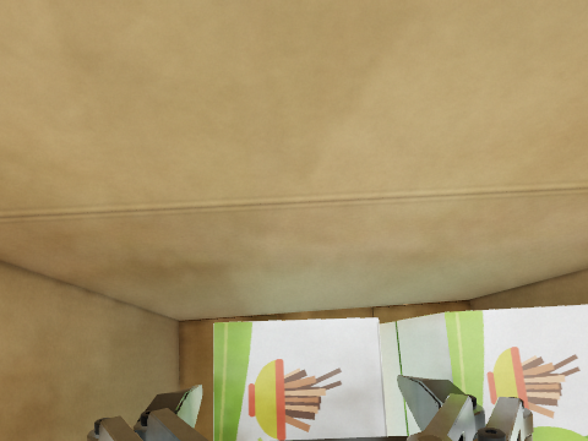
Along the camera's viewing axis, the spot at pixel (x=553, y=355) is 21.0 cm out.
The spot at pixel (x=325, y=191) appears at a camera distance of 12.5 cm.
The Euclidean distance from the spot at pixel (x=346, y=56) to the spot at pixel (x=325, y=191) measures 5.6 cm.
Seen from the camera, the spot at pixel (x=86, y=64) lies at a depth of 7.0 cm.
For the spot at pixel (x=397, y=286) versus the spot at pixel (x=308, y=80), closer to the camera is the spot at pixel (x=308, y=80).
